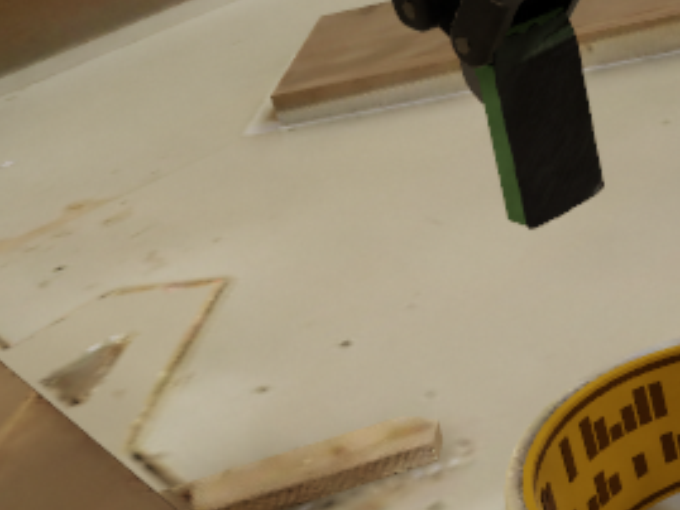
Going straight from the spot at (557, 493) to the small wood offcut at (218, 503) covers 11 cm.
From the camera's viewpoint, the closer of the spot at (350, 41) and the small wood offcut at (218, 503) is the small wood offcut at (218, 503).
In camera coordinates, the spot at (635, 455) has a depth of 28 cm.
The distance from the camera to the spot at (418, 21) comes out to 27 cm.
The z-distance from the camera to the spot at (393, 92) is 61 cm.
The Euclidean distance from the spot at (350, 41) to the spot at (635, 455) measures 44 cm.
